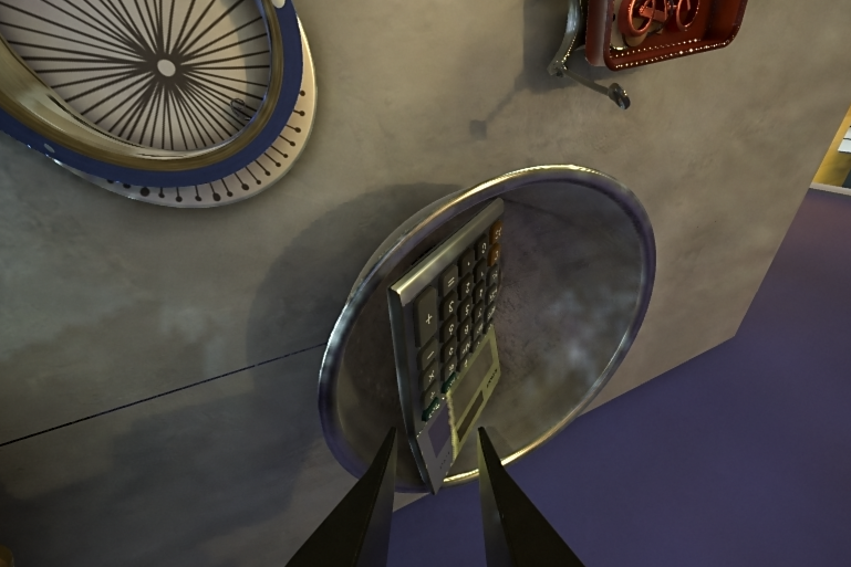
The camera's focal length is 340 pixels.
How far away along the pointing direction is the point at (527, 88) from the gripper fingertips? (Unit: millimeters) -> about 69 millimeters
Is the gripper more to the left than the point at (479, 544) is? Write 1 for yes and 0 for no. -> 1
how much to move the arm left or right and up or down so it lines up with the point at (527, 88)
(Unit: millimeters) -> 51 millimeters right, 174 millimeters up
Relative to the gripper's current aim, how far over and up or down is the point at (629, 526)? (Unit: millimeters) -> 179 millimeters right, 188 millimeters down
How far above or below the gripper's pointing line is the point at (479, 544) in the wrist camera image? (Unit: millimeters) -> 201 millimeters down
Would the point at (629, 526) remain out ahead of the end effector after it moves 58 millimeters forward? Write 1 for yes and 0 for no. -> 1
What's the remaining forward stroke to the point at (479, 544)? (Unit: millimeters) -> about 129 millimeters
